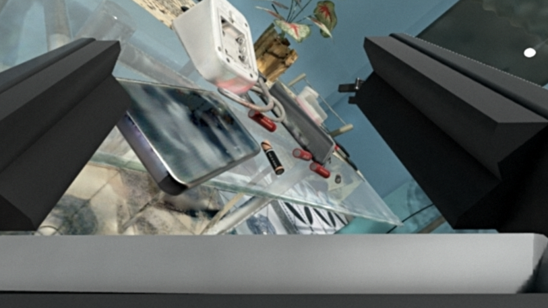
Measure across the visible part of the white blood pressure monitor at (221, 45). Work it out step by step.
True span ≈ 12.8 cm
Edge pixels: (193, 6), (252, 87)
Span in pixels = √((252 − 193)² + (87 − 6)²) = 100 px
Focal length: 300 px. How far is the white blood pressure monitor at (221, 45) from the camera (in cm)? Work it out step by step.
Distance = focal length × true span ÷ span in pixels = 300 × 12.8 ÷ 100 = 38.4 cm
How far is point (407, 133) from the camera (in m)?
0.071
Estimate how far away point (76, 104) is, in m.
0.076
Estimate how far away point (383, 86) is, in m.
0.088
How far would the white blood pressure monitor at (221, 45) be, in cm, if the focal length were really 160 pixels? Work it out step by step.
Distance = focal length × true span ÷ span in pixels = 160 × 12.8 ÷ 100 = 20.5 cm
